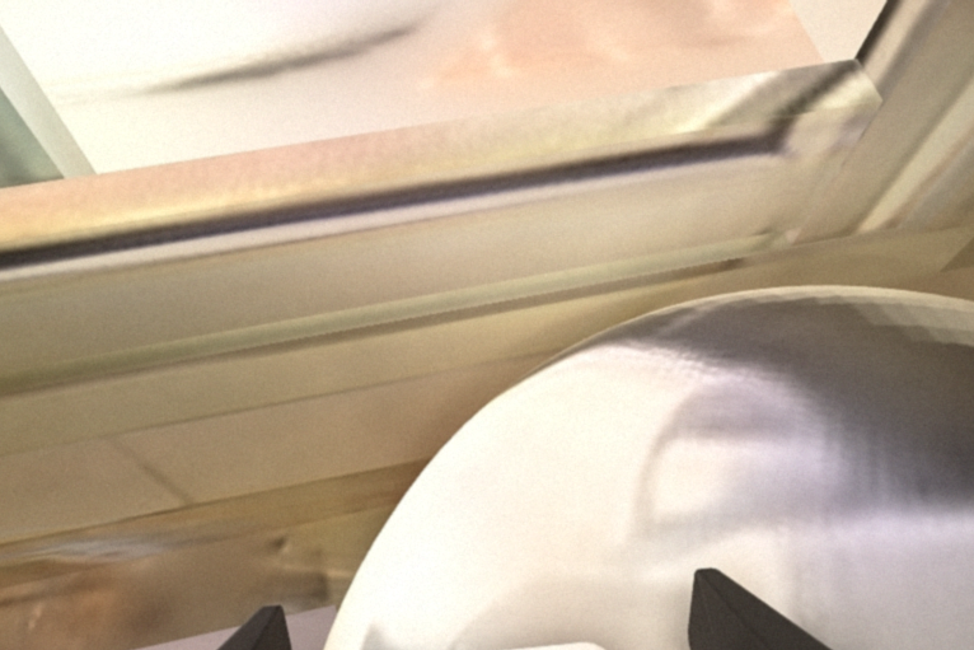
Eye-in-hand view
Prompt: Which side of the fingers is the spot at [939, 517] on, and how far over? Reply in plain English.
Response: Probably 8.0 cm to the right.

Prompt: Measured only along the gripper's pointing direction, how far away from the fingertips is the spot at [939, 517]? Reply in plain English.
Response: Something like 1.9 cm.

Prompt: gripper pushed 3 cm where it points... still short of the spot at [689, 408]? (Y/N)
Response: Y

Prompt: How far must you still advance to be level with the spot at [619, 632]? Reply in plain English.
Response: 0.9 cm forward.

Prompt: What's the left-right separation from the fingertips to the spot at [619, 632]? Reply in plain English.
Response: Maybe 2.2 cm to the right.

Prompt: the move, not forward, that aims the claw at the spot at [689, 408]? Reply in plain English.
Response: Adjust 4.5 cm to the right and 0.6 cm up.

